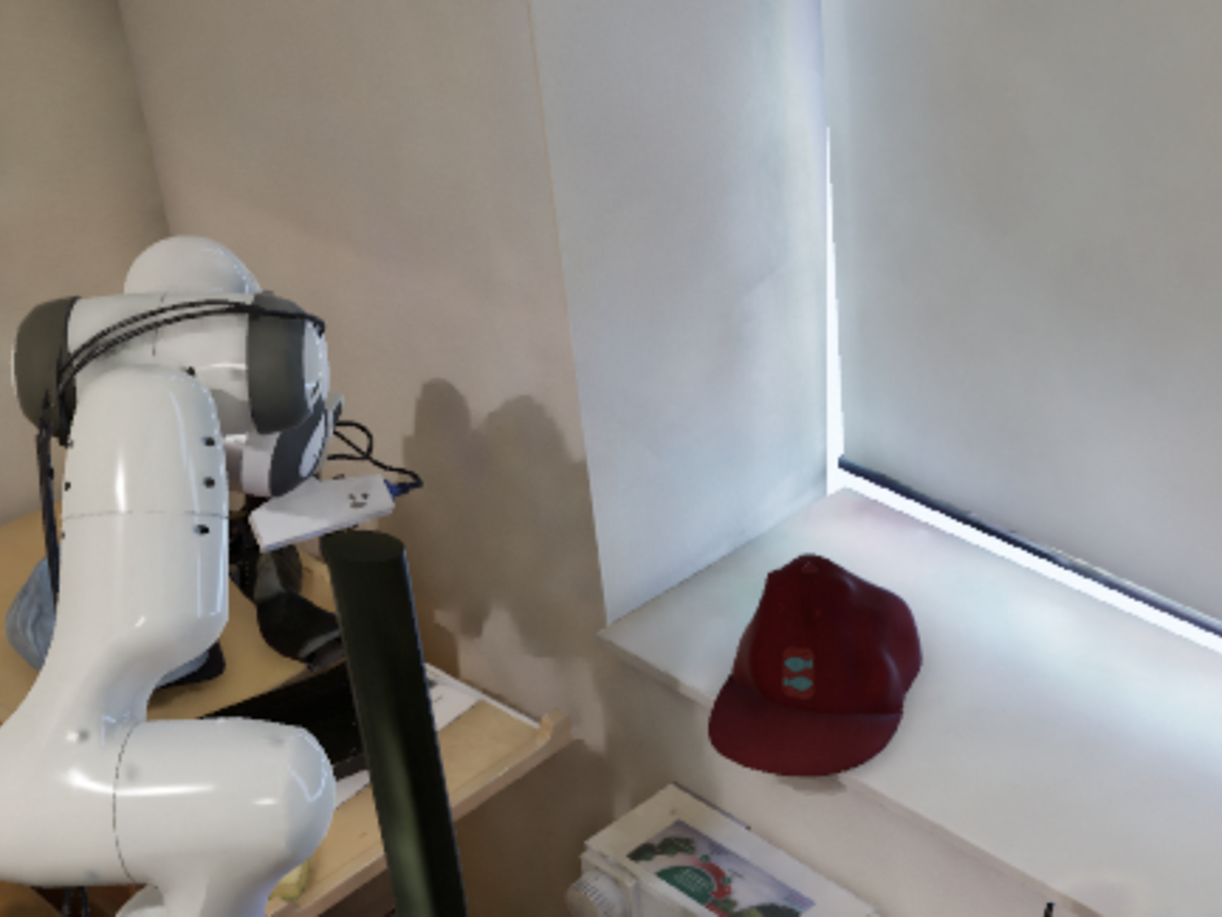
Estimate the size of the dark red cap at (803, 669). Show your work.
Actual size ~ 18.0 cm
Endpoints: (739, 643), (902, 710)
Apparent size = sqrt((902 - 739)**2 + (710 - 643)**2) = 176 px
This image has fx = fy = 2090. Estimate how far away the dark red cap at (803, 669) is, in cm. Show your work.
Depth = focal length * actual size / apparent size = 2090 * 18.0 / 176 = 213.8 cm
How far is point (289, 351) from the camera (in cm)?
152.5
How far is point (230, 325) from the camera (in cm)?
152.2
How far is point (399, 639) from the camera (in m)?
1.08
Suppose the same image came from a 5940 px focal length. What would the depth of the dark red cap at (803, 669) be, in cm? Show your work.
Depth = focal length * actual size / apparent size = 5940 * 18.0 / 176 = 607.5 cm
